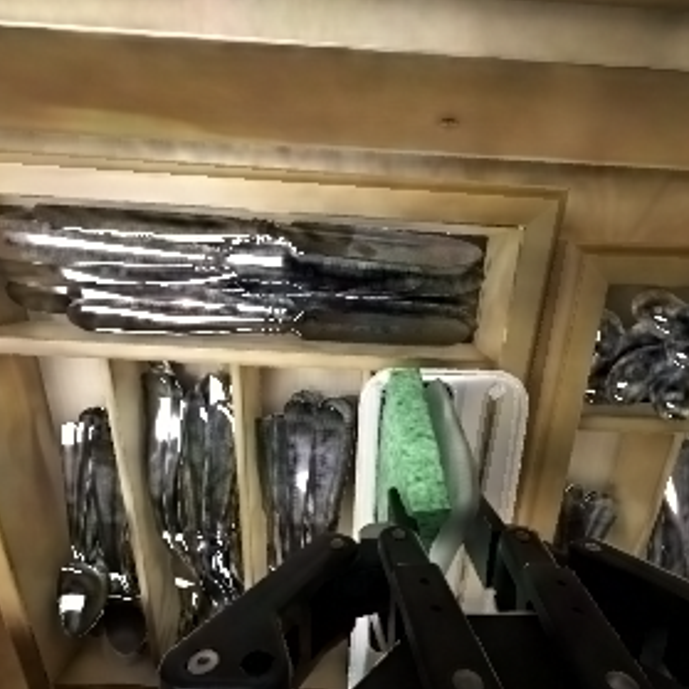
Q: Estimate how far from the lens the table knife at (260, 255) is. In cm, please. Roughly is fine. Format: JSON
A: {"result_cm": 22}
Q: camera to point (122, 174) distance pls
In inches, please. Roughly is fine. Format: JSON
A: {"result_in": 7}
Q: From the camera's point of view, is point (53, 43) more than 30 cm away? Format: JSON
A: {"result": false}
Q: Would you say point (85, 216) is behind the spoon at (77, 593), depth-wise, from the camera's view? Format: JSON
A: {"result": false}
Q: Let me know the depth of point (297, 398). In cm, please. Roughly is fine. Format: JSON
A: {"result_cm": 25}
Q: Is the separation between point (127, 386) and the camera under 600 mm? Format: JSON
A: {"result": true}
